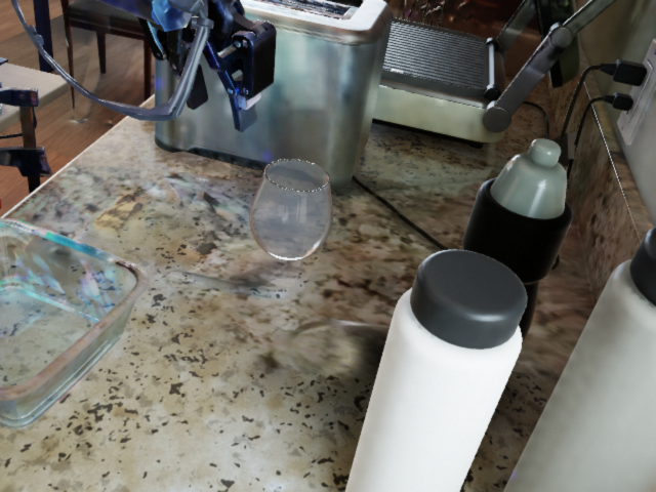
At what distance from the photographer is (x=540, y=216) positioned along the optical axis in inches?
17.23

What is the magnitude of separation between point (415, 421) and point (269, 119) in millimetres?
501

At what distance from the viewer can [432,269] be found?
1.113 feet

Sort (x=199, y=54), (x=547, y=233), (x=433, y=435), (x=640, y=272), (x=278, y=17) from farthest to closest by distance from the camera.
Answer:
(x=278, y=17), (x=547, y=233), (x=199, y=54), (x=433, y=435), (x=640, y=272)

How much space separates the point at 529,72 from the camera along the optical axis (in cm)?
88.1

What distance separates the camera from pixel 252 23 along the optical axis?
485 millimetres

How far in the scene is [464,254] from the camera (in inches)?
13.98

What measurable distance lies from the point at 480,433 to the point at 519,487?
3.57 inches

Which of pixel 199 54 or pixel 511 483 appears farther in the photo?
pixel 511 483

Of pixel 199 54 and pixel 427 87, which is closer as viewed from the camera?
pixel 199 54

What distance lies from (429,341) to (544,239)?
152mm

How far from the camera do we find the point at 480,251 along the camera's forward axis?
1.512ft

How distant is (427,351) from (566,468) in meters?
0.130

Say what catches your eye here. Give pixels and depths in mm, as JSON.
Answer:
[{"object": "clear container", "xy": [285, 219], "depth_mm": 639}, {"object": "plug", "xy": [632, 74], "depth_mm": 757}, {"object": "power cord", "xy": [379, 198], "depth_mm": 815}]

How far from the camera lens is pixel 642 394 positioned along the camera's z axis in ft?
1.101

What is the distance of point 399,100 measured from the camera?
3.119 feet

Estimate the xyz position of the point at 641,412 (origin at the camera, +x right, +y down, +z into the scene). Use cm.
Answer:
(16.2, 8.6, 34.0)

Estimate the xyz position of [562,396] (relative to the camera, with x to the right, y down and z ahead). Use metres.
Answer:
(0.137, 0.088, 0.384)
